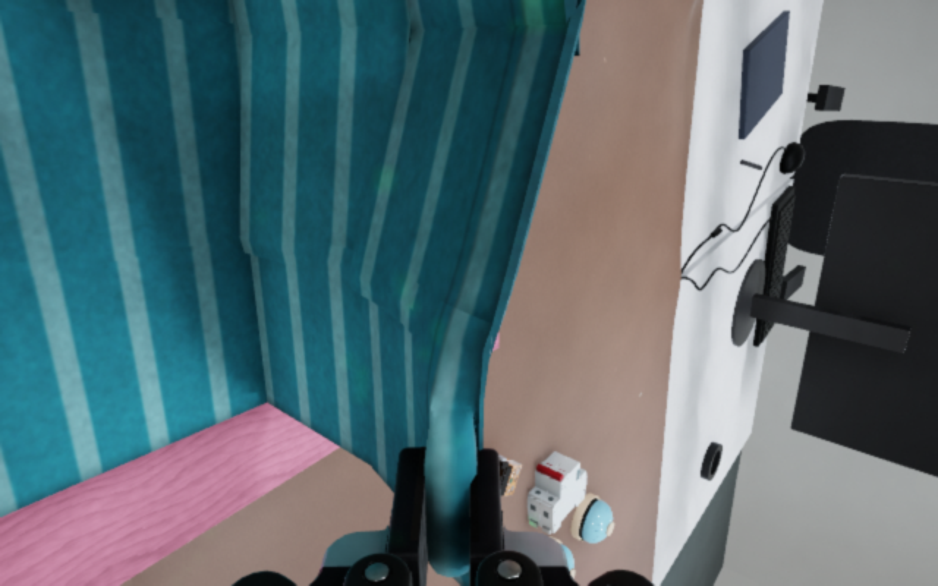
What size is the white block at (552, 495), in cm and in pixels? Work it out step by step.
True size ≈ 8.7 cm
Opposite edges: (538, 525), (572, 458)
Size in pixels = sqrt((572 - 538)^2 + (525 - 458)^2) = 75 px
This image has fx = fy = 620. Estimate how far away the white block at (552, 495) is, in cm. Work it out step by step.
Distance from the camera = focal length * true size / size in pixels = 620 * 8.7 / 75 = 71.9 cm
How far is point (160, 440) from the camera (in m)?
0.236
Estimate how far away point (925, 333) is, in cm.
117.4
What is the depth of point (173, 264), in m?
0.224
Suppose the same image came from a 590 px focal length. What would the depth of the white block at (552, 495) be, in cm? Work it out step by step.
Distance from the camera = focal length * true size / size in pixels = 590 * 8.7 / 75 = 68.4 cm
